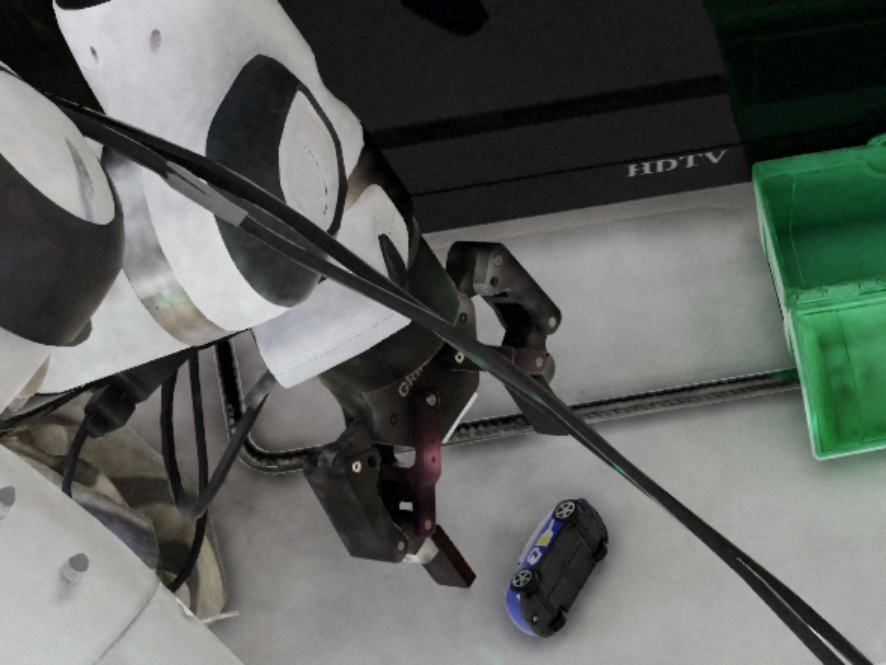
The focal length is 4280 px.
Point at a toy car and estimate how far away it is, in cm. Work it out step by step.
Position in the image: (585, 540)
Endpoints: (524, 547), (584, 583)
Apparent size = sqrt((584 - 524)^2 + (583 - 547)^2) = 70 px
True size: about 3.4 cm
Depth = focal length * true size / apparent size = 4280 * 3.4 / 70 = 207.9 cm
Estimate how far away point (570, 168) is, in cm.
205.5
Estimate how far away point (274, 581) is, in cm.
201.8
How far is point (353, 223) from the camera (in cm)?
180.9
